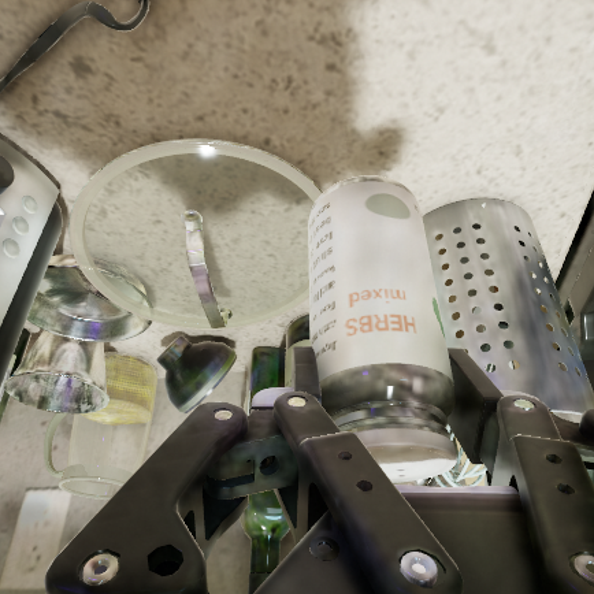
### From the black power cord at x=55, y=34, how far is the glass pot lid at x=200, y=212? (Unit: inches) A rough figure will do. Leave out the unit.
6

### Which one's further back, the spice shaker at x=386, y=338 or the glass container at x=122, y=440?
glass container

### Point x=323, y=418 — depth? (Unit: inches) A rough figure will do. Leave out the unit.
5

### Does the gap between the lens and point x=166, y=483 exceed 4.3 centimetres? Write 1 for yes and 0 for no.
1

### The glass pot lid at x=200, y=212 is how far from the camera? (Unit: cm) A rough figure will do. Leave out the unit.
37

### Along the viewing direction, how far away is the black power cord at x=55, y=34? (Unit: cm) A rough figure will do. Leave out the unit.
28

